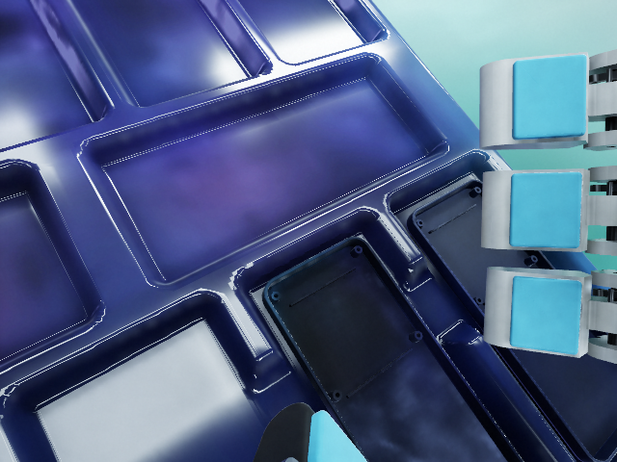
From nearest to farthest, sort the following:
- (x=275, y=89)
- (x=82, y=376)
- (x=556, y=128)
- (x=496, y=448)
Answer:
(x=556, y=128)
(x=82, y=376)
(x=496, y=448)
(x=275, y=89)

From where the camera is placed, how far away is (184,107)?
0.615 feet

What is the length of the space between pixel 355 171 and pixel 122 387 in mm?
136

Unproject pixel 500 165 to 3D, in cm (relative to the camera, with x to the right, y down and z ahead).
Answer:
(10.0, -3.4, 22.3)

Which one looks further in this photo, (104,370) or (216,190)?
(216,190)

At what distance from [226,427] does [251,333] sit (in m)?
0.033

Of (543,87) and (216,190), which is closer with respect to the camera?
(543,87)

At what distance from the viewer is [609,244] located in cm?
12.6

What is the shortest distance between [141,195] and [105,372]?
0.070m

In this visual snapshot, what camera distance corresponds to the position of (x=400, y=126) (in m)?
0.233

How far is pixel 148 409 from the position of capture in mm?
144

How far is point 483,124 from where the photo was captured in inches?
5.09

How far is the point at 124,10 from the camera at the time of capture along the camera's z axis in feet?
0.716

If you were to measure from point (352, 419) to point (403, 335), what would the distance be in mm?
40

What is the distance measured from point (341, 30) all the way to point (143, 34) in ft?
0.367

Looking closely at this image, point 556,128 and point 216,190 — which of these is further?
point 216,190

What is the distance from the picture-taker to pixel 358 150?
0.714 feet

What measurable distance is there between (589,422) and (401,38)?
8.37 inches

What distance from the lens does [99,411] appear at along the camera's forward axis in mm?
140

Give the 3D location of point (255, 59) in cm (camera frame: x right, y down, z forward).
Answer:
(-2.6, -8.7, 21.7)

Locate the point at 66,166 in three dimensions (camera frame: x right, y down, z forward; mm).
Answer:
(-91, -24, 162)

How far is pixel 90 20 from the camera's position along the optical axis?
0.210 meters

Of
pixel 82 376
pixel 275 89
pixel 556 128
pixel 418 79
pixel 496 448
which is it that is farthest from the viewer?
pixel 418 79
